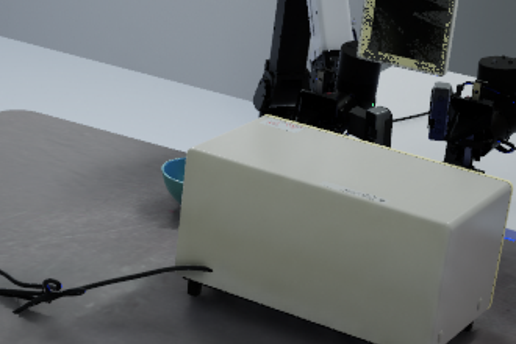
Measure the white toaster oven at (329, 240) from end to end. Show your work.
True size ≈ 40.8 cm
Opposite edges: (181, 200), (495, 286)
Size in the image = √((495 − 181)² + (286 − 200)²) = 326 px
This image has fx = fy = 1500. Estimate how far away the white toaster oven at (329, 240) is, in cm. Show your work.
Distance from the camera = focal length × true size / size in the image = 1500 × 40.8 / 326 = 187.7 cm
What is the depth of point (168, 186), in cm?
221.7
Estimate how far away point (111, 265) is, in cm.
204.7
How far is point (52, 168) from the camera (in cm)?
237.2
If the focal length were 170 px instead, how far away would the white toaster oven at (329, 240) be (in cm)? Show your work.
Distance from the camera = focal length × true size / size in the image = 170 × 40.8 / 326 = 21.3 cm
